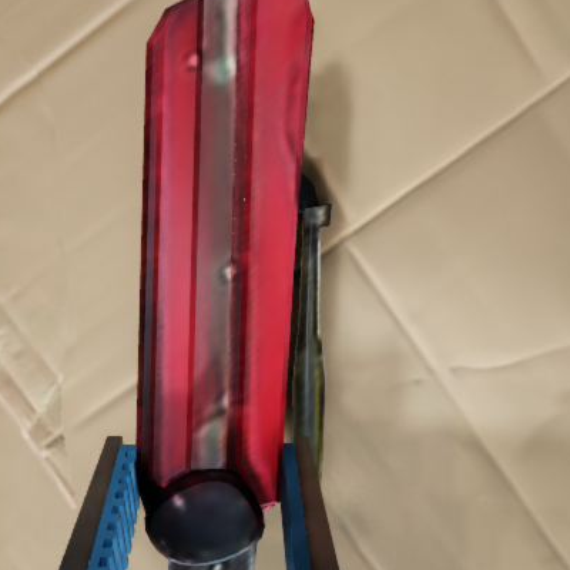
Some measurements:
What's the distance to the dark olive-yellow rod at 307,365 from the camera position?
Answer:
20.5 centimetres.
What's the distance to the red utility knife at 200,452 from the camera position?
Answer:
12.0 centimetres.
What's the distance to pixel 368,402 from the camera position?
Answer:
21.8 centimetres.
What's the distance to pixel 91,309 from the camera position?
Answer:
20.8 centimetres.
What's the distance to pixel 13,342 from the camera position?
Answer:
20.6 centimetres.
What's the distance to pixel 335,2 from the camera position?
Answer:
21.1 centimetres.
